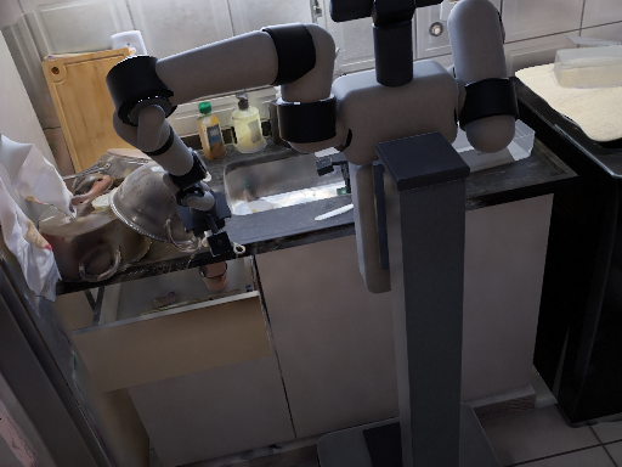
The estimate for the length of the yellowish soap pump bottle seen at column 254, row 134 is 13 centimetres.
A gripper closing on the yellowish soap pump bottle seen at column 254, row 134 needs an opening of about 7 centimetres.
